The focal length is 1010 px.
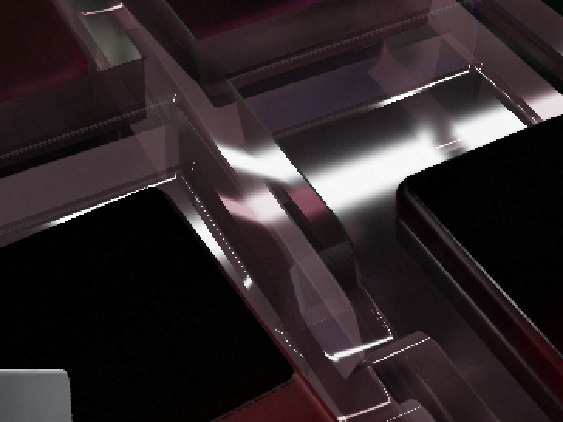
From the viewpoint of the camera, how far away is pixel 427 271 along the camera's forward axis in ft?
0.69

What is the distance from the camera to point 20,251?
20.1 cm

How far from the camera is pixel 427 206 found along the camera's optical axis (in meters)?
0.20

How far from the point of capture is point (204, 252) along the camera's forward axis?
0.20 meters

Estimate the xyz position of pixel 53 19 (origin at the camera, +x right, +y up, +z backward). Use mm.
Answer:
(-58, 49, -261)

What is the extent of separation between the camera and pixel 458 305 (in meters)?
0.20

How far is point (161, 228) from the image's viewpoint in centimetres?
20.4

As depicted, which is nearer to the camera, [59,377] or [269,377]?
[59,377]

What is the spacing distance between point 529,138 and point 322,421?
0.276 ft

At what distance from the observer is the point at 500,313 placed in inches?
7.37

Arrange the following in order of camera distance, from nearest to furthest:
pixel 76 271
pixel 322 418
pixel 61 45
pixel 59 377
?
pixel 59 377
pixel 322 418
pixel 76 271
pixel 61 45

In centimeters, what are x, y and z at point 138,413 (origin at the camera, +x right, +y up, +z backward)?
(-2.4, -3.4, -17.2)

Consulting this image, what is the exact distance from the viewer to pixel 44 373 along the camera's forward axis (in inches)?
4.00

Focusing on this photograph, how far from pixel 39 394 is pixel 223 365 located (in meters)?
0.08

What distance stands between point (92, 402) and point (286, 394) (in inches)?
1.30

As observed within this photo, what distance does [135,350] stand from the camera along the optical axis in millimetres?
182

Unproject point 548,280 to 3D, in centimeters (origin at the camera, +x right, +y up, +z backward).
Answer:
(5.0, -1.3, -18.8)

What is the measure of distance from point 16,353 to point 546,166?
0.369 ft

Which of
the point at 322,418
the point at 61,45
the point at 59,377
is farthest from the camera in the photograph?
the point at 61,45

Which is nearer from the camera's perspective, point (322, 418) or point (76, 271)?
point (322, 418)

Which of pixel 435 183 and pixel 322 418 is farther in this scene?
pixel 435 183

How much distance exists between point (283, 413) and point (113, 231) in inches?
2.18
